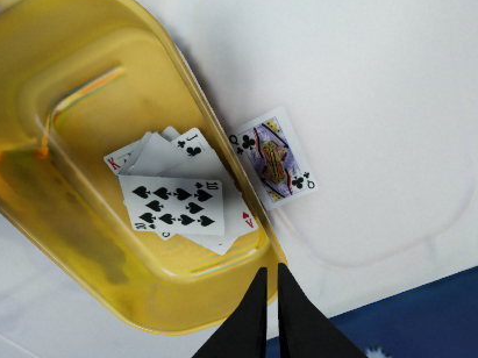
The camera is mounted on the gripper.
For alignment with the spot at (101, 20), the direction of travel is left.
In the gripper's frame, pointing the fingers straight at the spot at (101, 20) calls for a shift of 10.7cm to the left and 11.5cm up.
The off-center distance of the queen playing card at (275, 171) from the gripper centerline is 0.4cm to the right.
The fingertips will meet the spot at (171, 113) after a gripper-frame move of 8.2cm to the left, 5.6cm up and 12.7cm forward.
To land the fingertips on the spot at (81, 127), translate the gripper 15.8cm to the left, 4.5cm up and 12.6cm forward.
